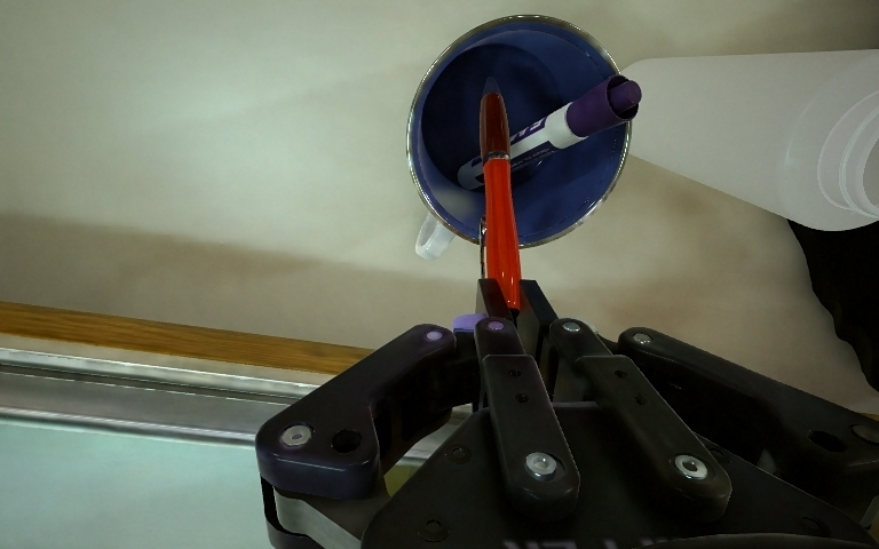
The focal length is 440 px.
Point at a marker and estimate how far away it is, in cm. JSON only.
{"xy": [530, 140], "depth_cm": 20.9}
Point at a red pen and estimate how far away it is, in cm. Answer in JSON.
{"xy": [492, 151], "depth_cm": 19.4}
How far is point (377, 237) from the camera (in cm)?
29.9
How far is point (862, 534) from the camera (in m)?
0.071
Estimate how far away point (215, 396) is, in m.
0.213
